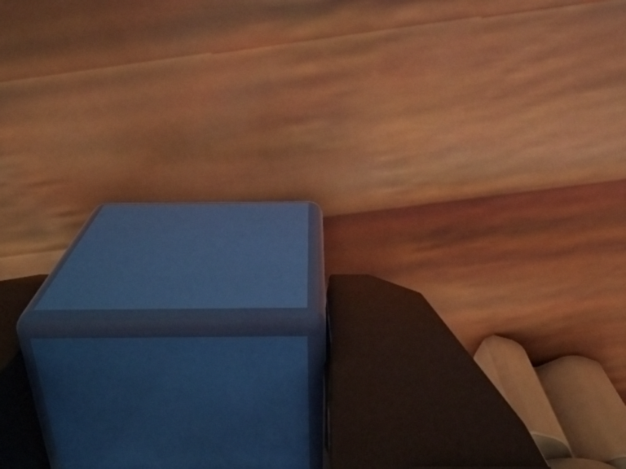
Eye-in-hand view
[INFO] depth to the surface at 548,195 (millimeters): 113
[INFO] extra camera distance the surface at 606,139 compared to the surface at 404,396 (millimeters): 48
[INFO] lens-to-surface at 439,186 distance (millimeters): 112
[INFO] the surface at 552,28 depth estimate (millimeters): 101
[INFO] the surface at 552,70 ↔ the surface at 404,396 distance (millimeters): 65
